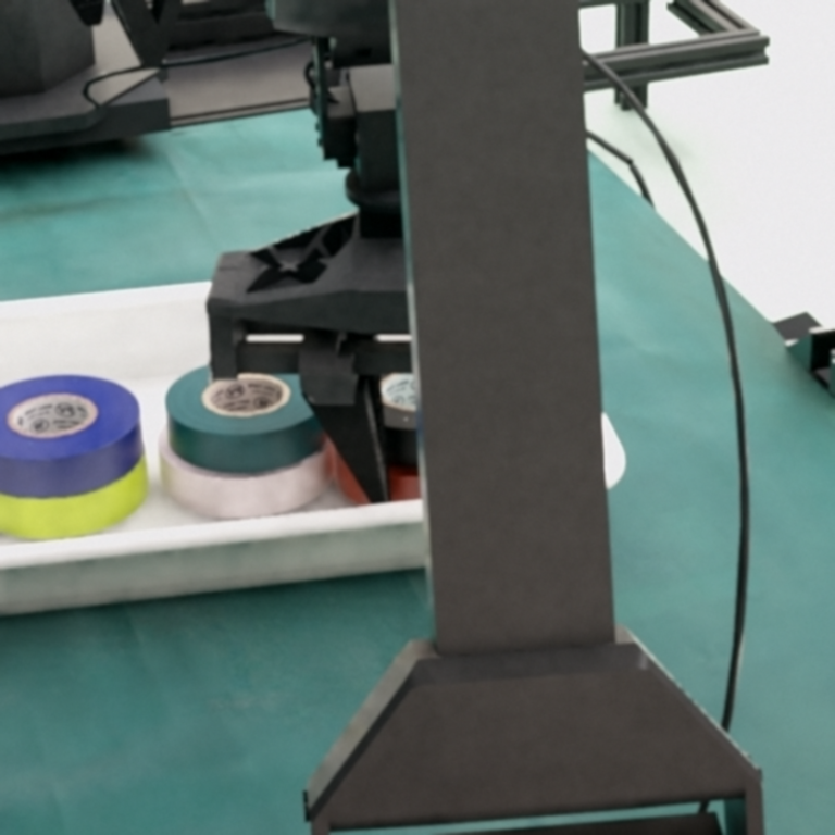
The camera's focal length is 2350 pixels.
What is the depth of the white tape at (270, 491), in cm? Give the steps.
Real size ≈ 7.3 cm
Edge pixels: (158, 467), (330, 482)
Apparent size = sqrt((330 - 158)^2 + (482 - 467)^2) = 173 px
Distance = focal length * real size / apparent size = 2350 * 7.3 / 173 = 99.2 cm
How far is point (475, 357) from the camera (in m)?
0.515
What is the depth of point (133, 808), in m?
0.826
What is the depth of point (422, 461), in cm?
52.4
